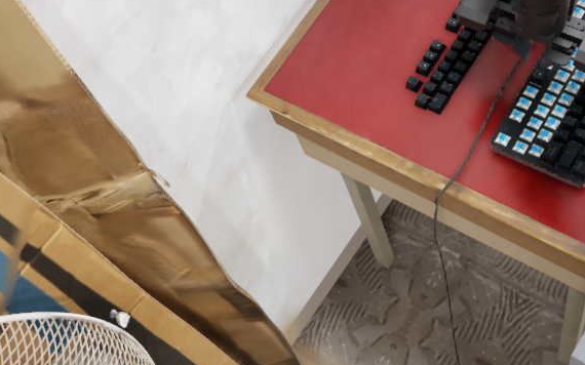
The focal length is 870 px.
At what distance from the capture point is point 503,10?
1.012 metres

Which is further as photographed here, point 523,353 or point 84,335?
point 523,353

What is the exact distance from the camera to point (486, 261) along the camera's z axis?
74.21 inches

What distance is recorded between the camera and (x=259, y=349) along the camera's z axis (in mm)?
1535

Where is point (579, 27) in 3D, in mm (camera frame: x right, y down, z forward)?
(330, -179, 992)

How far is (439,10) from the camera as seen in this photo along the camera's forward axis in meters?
1.207

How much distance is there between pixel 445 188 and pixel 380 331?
85.1cm

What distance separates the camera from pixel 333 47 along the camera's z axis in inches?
48.07

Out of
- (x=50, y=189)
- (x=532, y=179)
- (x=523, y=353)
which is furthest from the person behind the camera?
(x=523, y=353)

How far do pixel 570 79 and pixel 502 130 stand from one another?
0.111 metres

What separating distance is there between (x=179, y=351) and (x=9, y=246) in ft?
1.205

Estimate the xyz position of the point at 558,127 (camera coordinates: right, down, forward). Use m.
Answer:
(0.330, -0.068, 1.074)

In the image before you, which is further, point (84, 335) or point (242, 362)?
point (242, 362)

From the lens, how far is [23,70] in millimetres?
755

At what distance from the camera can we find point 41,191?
0.960 m

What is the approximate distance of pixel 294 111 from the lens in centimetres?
119.0

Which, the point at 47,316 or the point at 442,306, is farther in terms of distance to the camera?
the point at 442,306

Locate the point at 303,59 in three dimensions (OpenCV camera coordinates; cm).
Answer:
(1.5, -17.4, 122.4)

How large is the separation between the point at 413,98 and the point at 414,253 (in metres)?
0.828

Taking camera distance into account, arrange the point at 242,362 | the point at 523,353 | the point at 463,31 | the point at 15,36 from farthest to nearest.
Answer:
1. the point at 523,353
2. the point at 242,362
3. the point at 463,31
4. the point at 15,36

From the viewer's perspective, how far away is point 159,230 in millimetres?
1060

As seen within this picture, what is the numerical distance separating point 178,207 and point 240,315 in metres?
0.399

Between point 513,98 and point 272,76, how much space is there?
13.15 inches
